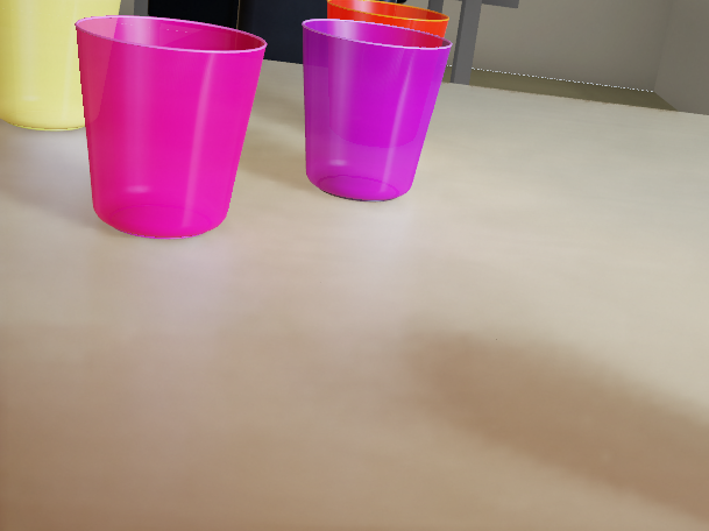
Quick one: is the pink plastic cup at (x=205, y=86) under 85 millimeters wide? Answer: Yes.
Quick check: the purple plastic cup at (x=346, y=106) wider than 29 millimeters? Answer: Yes.
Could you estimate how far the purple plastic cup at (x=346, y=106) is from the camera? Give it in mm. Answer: Around 487 millimeters.
